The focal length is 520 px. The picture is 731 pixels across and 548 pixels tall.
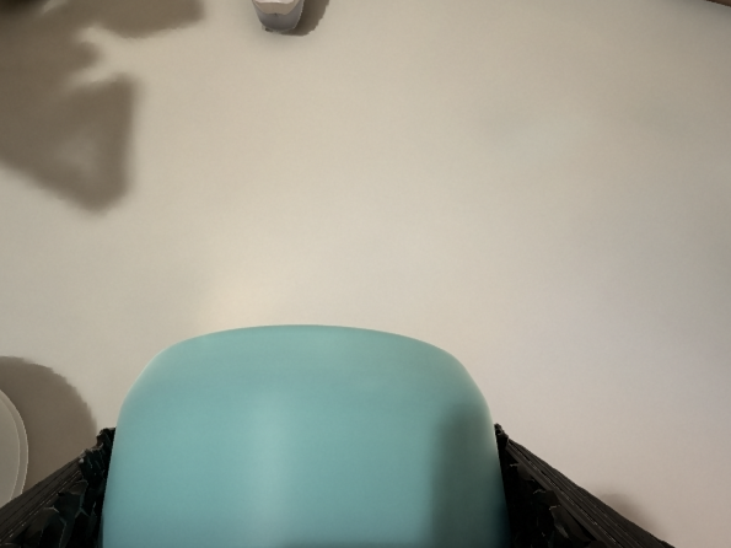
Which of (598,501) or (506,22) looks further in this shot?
(506,22)

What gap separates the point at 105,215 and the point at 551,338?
201 millimetres

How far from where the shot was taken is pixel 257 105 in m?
0.261

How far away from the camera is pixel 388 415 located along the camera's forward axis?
6.4 cm

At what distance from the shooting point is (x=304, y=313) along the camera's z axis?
21.2 centimetres

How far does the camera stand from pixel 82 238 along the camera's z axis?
0.225m

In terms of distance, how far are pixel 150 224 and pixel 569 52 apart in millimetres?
229

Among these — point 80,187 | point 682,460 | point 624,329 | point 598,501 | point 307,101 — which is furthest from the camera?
point 307,101

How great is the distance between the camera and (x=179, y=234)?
0.227 meters

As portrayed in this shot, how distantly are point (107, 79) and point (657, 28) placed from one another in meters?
0.294

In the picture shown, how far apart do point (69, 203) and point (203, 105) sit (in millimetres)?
82

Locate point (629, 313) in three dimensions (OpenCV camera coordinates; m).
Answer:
(0.104, 0.016, 0.214)

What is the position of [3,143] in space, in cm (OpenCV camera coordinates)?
(-18.3, -6.6, 24.8)

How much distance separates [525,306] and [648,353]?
4.8 cm

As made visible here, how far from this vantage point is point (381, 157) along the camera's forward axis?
9.72 inches

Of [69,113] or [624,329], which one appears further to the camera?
[69,113]

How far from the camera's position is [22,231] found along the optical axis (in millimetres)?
226

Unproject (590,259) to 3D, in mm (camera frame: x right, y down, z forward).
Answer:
(94, -6, 225)

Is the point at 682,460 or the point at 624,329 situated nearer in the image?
the point at 682,460

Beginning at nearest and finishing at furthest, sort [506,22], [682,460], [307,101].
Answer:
[682,460], [307,101], [506,22]

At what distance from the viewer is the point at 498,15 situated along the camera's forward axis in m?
0.290

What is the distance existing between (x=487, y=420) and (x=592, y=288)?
0.160 m

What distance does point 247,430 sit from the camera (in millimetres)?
61
